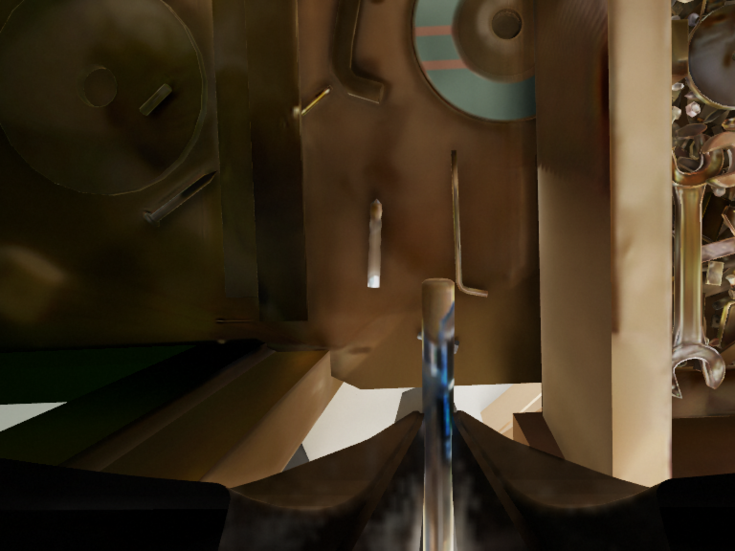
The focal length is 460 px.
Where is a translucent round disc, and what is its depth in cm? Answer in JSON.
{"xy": [61, 60], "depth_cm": 25.2}
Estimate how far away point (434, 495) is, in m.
0.102
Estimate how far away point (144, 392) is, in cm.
18.8
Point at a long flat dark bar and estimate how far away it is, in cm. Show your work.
Location: (278, 224)
Edge pixels: (219, 162), (303, 159)
Size in pixels = sqrt((303 - 219)^2 + (162 - 159)^2) = 84 px
Physical size: about 4.8 cm
Depth = focal length * physical size / size in pixels = 460 * 4.8 / 84 = 26.3 cm
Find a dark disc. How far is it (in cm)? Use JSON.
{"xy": [722, 86], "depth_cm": 20.9}
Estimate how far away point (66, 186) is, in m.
0.257
